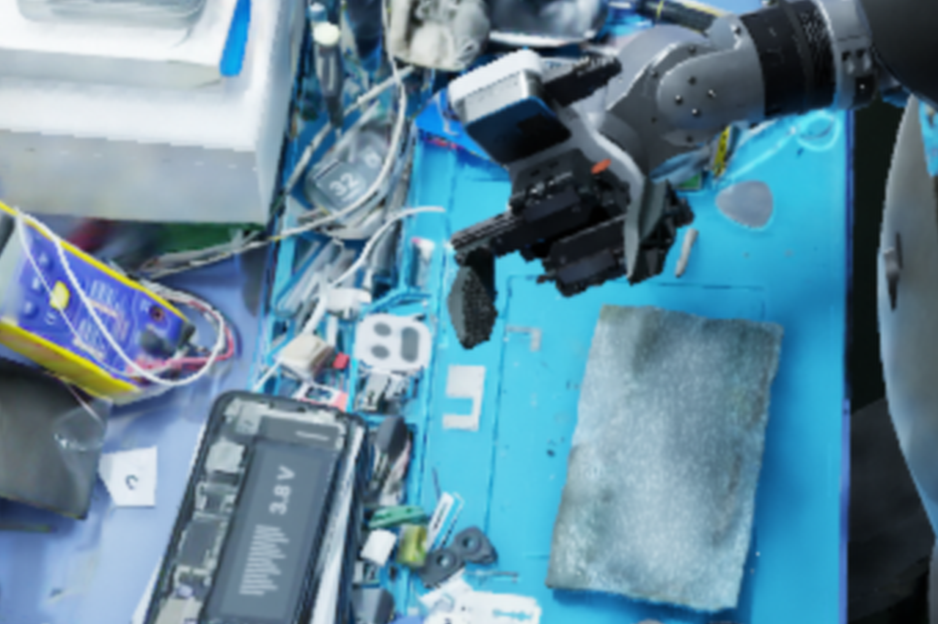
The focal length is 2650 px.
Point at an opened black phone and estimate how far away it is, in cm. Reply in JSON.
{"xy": [210, 578], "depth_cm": 130.0}
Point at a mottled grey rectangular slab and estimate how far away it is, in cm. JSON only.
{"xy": [653, 509], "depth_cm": 136.6}
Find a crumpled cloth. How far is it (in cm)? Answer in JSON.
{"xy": [441, 23], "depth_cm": 149.5}
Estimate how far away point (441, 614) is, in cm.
133.2
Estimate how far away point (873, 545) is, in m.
1.512
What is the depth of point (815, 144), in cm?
150.9
